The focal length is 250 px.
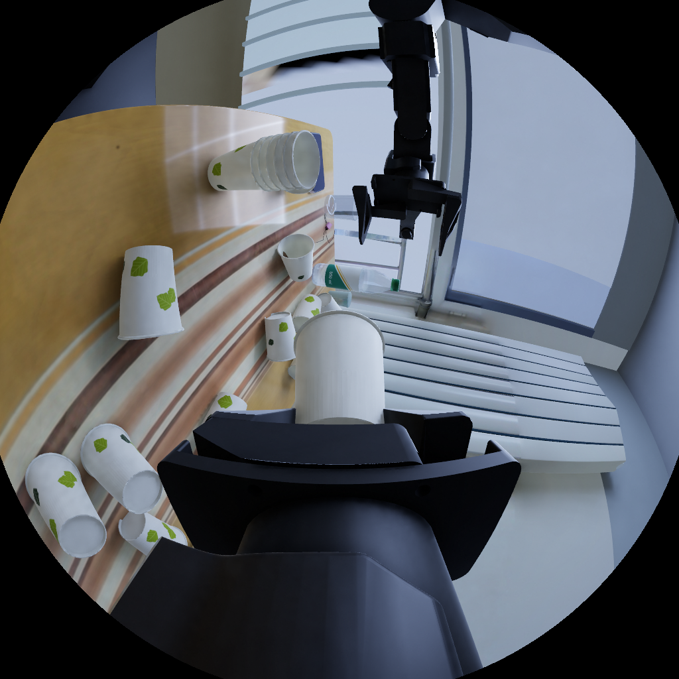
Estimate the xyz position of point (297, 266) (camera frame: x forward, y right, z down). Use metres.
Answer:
(0.462, -0.082, -0.141)

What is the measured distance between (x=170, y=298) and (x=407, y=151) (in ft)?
1.224

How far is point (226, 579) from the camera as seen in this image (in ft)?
0.073

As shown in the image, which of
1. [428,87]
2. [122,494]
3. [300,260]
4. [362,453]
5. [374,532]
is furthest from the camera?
[300,260]

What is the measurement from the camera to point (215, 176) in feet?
0.781

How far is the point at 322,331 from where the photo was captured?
16.5 cm

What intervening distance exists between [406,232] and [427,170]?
4.41 inches

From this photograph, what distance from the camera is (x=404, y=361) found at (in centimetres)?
85.0

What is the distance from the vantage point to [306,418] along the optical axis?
12.3 centimetres

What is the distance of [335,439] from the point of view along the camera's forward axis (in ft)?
0.229

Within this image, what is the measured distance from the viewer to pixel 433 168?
29.0 cm

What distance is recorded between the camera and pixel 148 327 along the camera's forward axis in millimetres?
170

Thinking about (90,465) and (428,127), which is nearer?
(90,465)

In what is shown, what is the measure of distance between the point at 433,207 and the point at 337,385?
317mm

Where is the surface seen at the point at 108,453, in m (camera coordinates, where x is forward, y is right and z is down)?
(0.141, -0.217, 0.107)

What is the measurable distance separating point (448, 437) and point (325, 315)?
0.397ft

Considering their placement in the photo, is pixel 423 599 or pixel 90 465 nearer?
pixel 423 599
